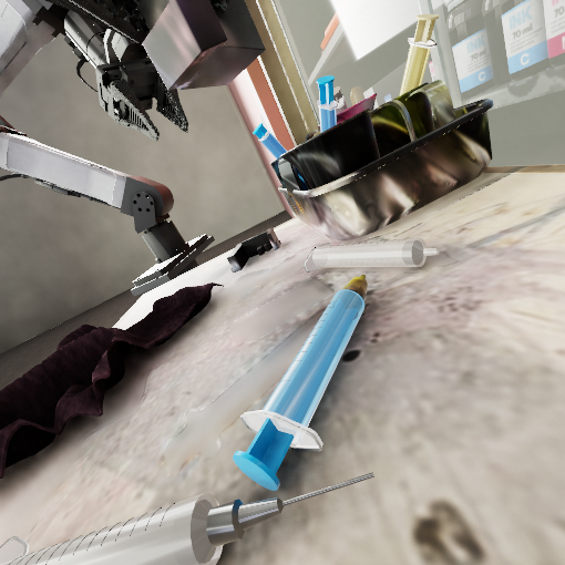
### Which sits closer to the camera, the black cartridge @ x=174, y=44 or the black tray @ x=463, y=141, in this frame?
the black cartridge

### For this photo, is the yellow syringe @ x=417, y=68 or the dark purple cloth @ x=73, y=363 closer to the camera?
the dark purple cloth

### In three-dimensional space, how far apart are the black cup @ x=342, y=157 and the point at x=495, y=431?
18.2 centimeters

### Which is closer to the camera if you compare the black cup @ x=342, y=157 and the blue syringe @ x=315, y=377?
the blue syringe

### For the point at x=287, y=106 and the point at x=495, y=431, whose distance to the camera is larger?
the point at x=287, y=106

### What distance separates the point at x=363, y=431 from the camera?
8.4 centimeters

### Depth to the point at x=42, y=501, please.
12.2 centimeters

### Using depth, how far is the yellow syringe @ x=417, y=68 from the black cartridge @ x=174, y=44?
20.3 centimeters

